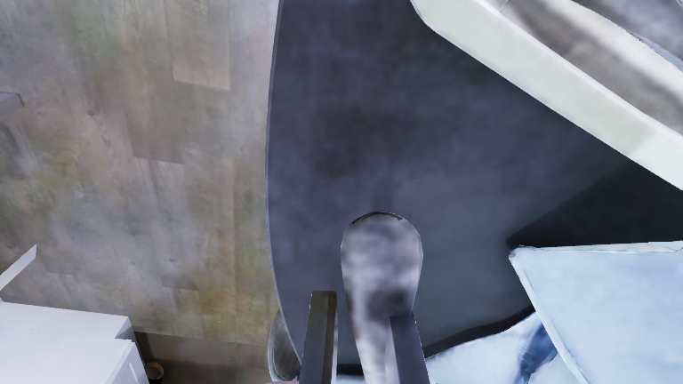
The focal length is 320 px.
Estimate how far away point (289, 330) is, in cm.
22.0
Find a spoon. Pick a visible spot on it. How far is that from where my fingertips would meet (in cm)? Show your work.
Where the fingertips would meet: at (358, 311), depth ≈ 9.8 cm
Spoon: at (390, 252), depth ≈ 7.3 cm
Ahead = object depth - fingertip depth = 7.3 - 9.8 = -2.5 cm
Right of the fingertips ≈ 0.6 cm
Down from the fingertips ≈ -2.3 cm
Total distance = √(ahead² + right² + down²) = √((-2.5)² + 0.6² + (-2.3)²) = 3.4 cm
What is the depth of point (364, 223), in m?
0.071
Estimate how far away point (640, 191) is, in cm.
14.9
